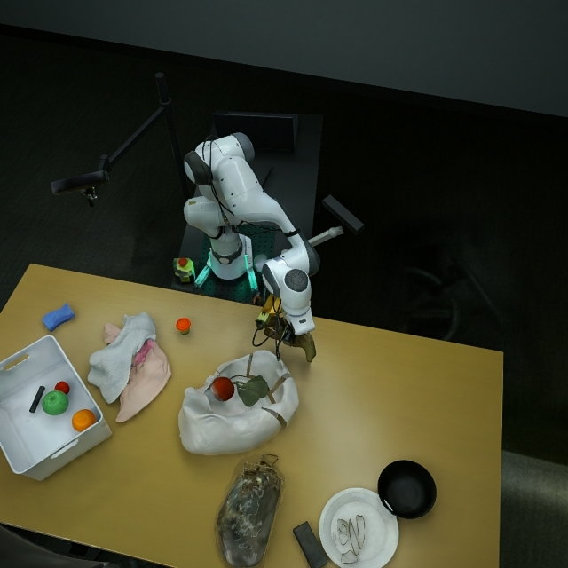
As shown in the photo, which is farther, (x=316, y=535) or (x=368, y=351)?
(x=368, y=351)

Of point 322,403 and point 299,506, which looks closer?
point 299,506

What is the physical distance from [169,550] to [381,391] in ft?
2.708

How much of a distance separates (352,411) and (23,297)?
130.8 cm

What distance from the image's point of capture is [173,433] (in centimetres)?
186.9

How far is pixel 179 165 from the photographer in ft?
8.031

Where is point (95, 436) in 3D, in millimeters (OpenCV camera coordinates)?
(-590, 476, 1793)

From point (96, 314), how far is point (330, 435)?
0.971 meters

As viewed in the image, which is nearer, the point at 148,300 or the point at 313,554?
the point at 313,554

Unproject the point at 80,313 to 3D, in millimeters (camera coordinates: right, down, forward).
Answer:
(-761, 111, 2140)

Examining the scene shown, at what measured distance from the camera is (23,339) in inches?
81.97

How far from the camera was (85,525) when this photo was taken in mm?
1712

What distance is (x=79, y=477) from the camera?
5.890 feet

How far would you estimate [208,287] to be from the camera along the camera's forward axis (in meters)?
2.307

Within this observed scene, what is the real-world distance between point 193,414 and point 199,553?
0.395 meters

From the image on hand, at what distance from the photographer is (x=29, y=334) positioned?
2.094 m

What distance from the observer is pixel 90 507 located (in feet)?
5.717
